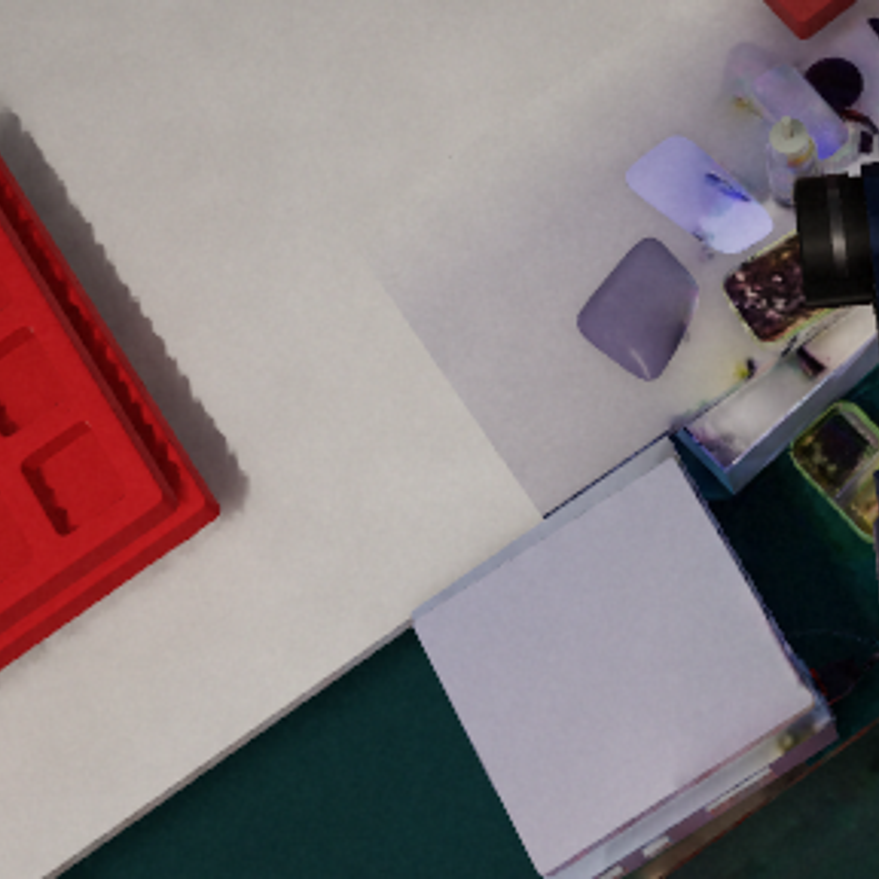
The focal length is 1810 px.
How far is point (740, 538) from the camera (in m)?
1.285
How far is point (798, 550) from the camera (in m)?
1.276
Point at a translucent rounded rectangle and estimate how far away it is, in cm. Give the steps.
Location: (679, 196)
Endpoints: (677, 222), (725, 174)
Apparent size = sqrt((725 - 677)^2 + (222 - 174)^2) = 68 px
Real size ≈ 4.8 cm
Depth = focal length * real size / apparent size = 1810 * 4.8 / 68 = 127.8 cm
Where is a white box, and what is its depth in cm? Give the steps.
Location: (614, 605)
Endpoints: (535, 525), (726, 811)
Apparent size = sqrt((726 - 535)^2 + (811 - 525)^2) = 344 px
Real size ≈ 22.5 cm
Depth = focal length * real size / apparent size = 1810 * 22.5 / 344 = 118.4 cm
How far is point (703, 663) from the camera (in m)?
1.128
